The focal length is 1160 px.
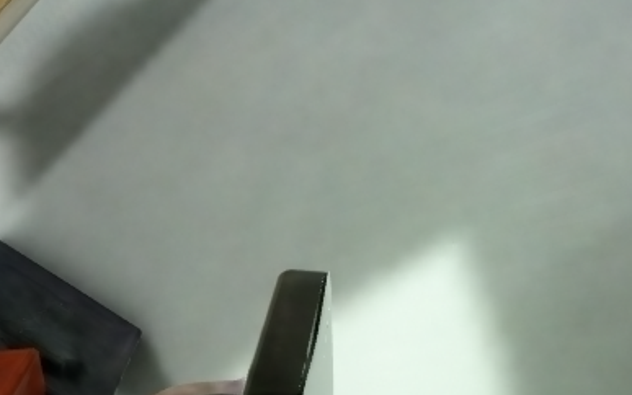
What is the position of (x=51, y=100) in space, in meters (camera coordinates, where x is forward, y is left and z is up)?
(0.342, 0.076, 0.028)

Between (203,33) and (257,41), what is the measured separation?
1.5 centimetres

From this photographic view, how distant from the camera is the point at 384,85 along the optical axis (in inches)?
13.08

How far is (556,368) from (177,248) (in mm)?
123

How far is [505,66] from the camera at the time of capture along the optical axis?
32.7cm

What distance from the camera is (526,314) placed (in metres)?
0.35

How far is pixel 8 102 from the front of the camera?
1.125 ft

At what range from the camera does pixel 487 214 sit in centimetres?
34.3

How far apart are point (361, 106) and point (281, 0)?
3.8 centimetres

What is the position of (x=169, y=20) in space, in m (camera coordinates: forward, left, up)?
(0.331, 0.041, 0.050)

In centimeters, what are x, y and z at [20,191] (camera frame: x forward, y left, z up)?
(35.2, 8.7, 0.2)

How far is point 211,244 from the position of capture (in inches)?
13.92

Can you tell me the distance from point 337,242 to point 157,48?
0.08 metres

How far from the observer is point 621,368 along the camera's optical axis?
35.8cm

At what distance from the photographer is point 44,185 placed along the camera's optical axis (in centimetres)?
35.1

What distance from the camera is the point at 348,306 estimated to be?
0.36 m

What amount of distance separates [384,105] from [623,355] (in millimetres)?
110
